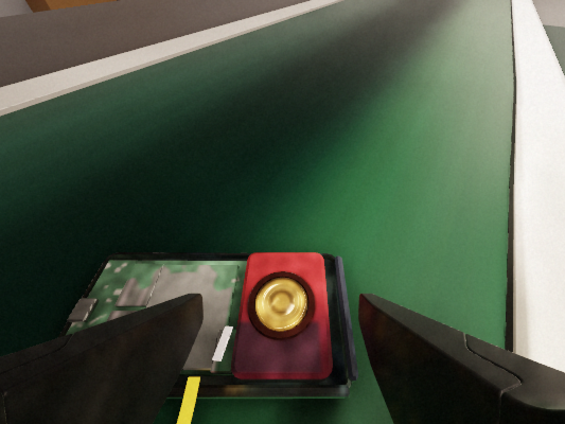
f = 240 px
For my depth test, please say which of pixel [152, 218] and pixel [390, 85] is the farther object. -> pixel [390, 85]
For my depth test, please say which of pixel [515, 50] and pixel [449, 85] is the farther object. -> pixel [515, 50]
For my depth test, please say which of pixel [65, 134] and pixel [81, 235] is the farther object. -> pixel [65, 134]
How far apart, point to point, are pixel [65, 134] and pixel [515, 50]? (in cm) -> 58.2 centimeters
